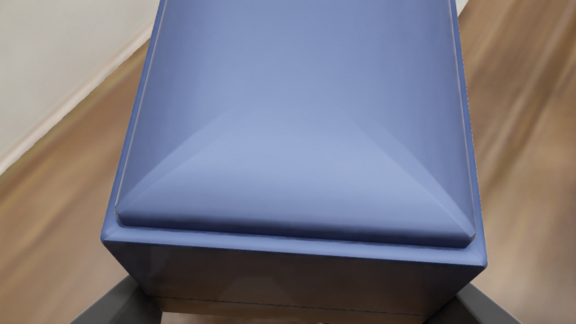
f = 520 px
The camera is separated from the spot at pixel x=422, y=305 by 9.5cm.
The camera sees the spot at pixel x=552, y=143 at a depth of 21.1cm.
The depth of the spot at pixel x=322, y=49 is 8.4cm.
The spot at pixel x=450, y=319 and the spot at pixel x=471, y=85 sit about 15.4cm from each other.
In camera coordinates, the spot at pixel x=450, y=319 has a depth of 9.4cm.
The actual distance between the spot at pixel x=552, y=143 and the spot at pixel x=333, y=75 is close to 16.4cm.
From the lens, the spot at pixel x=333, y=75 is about 8.2cm away.
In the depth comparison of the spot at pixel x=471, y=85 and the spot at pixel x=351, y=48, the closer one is the spot at pixel x=351, y=48.
